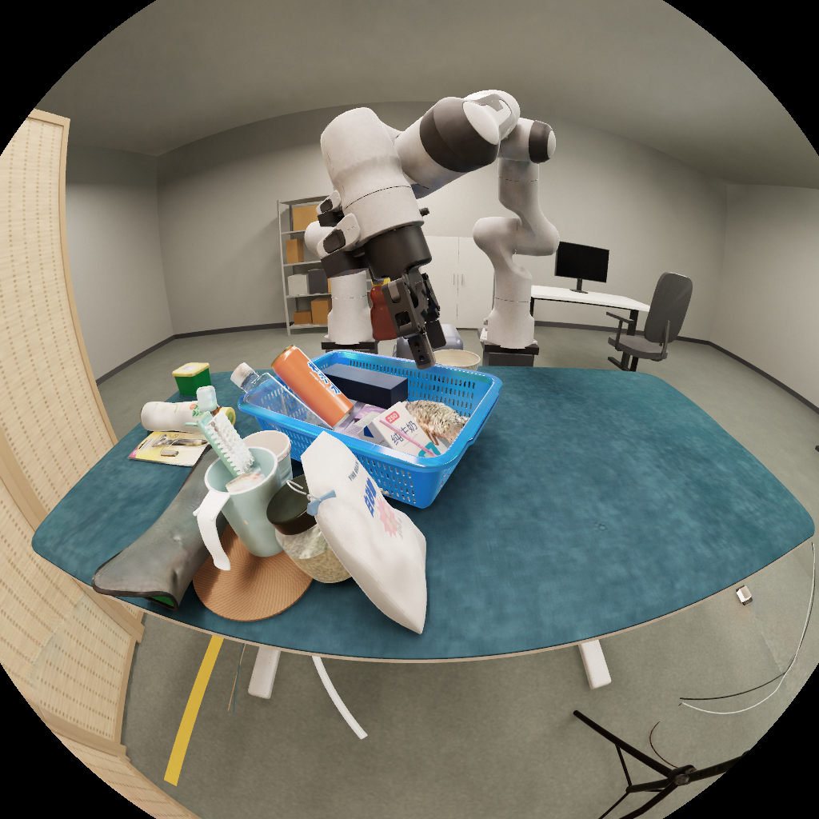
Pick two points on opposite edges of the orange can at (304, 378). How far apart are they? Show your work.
Actual size ≈ 14.6 cm
Edges: (280, 353), (344, 420)
Size in pixels = √((344 - 280)² + (420 - 353)²) = 93 px
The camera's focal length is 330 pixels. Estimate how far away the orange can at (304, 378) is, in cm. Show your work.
Distance from the camera = focal length · actual size / size in pixels = 330 · 14.6 / 93 = 51.8 cm
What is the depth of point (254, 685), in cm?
67.6
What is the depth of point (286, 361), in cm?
48.5
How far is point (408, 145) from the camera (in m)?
0.311
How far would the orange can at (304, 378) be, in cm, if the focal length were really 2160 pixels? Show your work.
Distance from the camera = focal length · actual size / size in pixels = 2160 · 14.6 / 93 = 339.1 cm
